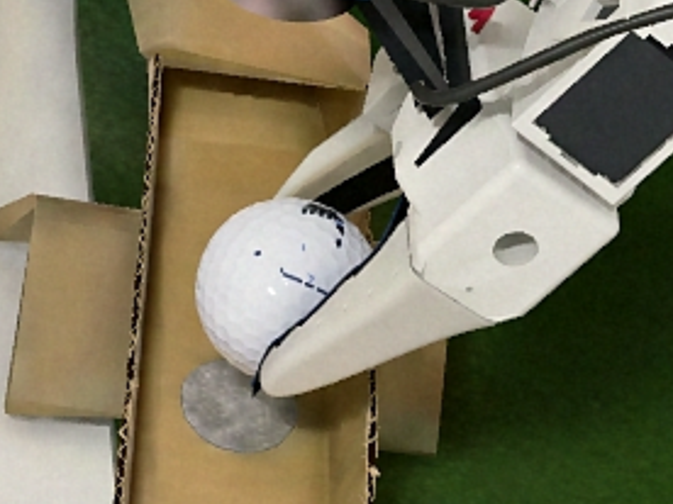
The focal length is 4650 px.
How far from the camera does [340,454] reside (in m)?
1.10

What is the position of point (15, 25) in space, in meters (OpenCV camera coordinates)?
(-0.088, -0.062, 1.277)

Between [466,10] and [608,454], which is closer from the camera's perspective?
[466,10]

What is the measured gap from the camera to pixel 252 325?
3.474 ft

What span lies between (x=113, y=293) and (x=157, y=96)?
0.05 m

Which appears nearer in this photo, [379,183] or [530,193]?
[530,193]

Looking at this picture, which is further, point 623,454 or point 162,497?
point 623,454

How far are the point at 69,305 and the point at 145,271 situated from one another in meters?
0.03

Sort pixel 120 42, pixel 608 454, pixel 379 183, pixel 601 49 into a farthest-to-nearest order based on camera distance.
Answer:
pixel 120 42, pixel 608 454, pixel 379 183, pixel 601 49

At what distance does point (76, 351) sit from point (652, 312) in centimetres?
17.3

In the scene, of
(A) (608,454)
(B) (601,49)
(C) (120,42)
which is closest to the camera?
(B) (601,49)

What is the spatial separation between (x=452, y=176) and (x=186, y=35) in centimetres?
15.2

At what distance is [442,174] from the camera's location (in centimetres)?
101.1

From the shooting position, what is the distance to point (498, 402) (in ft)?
3.87

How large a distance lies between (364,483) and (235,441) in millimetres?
42

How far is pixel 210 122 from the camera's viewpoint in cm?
116.6

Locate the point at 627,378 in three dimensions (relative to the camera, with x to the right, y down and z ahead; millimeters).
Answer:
(75, 33, 1200)

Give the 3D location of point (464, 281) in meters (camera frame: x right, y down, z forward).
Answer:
(0.028, 0.006, 1.014)

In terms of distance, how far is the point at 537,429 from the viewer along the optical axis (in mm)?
1174

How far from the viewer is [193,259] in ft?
3.72

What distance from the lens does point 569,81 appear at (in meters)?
0.98

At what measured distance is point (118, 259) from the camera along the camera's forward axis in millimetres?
1141

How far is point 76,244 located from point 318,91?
0.08m
